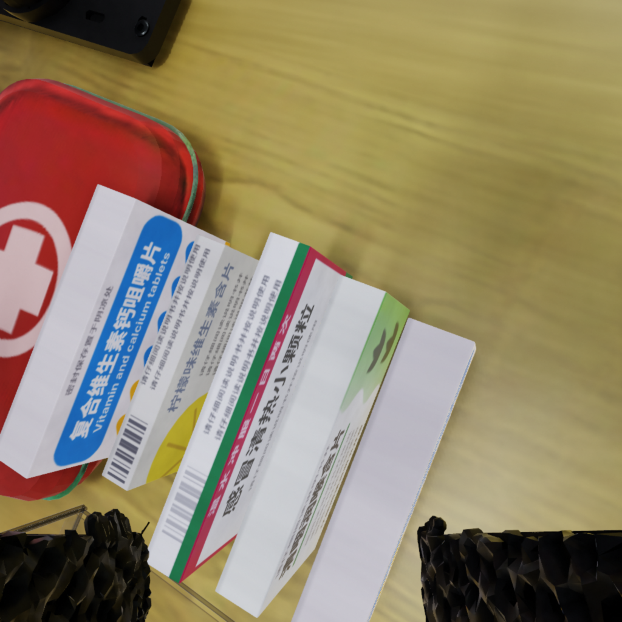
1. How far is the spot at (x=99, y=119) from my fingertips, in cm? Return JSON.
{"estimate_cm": 23.8}
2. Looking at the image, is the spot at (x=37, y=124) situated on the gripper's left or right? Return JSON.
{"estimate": "left"}
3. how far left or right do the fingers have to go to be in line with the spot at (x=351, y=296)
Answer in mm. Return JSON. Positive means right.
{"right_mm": 19}
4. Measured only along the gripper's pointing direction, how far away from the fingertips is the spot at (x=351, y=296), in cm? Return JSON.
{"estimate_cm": 9.3}
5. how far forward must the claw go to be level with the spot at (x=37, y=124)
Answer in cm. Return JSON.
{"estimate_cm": 17.2}
